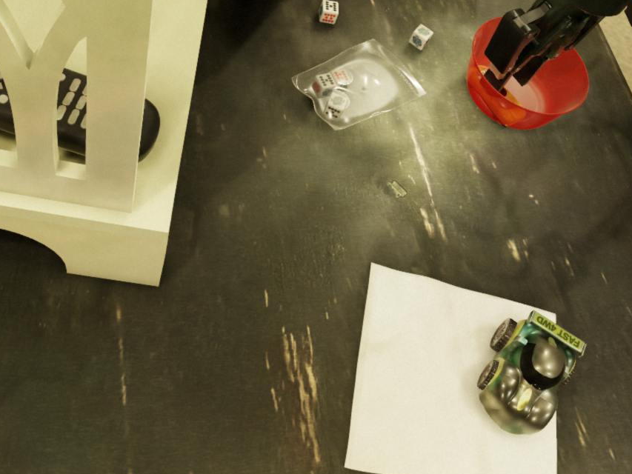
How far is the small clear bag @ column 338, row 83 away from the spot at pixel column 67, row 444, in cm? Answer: 38.3
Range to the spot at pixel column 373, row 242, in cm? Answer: 65.1
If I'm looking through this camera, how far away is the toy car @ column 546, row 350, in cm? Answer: 58.6
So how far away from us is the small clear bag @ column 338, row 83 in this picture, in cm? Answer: 69.7
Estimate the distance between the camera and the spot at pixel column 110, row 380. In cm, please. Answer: 54.0
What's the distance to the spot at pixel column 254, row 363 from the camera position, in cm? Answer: 57.4
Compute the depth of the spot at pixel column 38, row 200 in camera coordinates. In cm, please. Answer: 49.4
